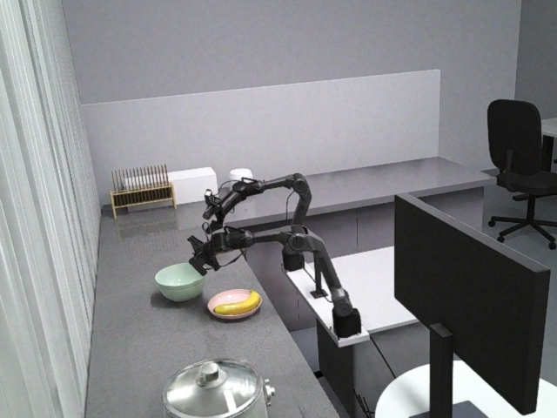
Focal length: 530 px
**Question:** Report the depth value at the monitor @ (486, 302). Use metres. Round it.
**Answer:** 1.1 meters

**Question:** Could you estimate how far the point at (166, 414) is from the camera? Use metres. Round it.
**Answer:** 1.2 meters

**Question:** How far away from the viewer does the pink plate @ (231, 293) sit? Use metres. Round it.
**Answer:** 1.9 meters

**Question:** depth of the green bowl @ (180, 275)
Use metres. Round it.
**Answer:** 2.0 meters

